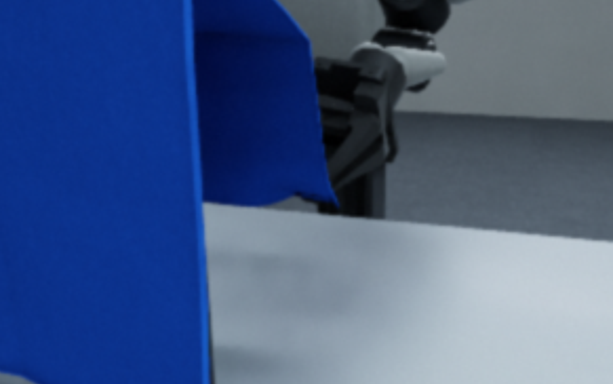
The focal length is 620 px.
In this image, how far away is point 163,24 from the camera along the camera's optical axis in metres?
0.262

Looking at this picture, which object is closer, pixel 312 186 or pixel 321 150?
pixel 321 150

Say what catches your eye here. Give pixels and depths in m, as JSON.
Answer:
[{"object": "blue towel", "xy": [83, 309], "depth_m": 0.360}]

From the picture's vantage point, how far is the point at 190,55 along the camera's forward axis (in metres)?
0.260

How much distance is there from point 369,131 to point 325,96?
0.173 feet

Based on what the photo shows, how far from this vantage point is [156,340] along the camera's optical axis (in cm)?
34.2

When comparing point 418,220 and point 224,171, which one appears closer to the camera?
point 224,171

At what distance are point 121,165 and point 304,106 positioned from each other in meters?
0.139

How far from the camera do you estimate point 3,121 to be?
1.089 ft

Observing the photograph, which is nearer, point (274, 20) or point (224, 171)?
point (274, 20)

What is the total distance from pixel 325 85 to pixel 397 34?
0.361ft

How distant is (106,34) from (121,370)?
0.642 feet

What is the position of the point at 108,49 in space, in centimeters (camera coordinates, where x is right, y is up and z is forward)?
(-9.0, 6.5, 27.9)

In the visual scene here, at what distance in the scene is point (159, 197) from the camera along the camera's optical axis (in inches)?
11.92

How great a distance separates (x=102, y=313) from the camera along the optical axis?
353mm

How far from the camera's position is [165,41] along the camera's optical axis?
0.265m

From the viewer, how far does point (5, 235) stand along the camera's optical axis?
0.373 meters

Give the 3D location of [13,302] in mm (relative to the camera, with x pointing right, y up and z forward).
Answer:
(-184, -69, 395)
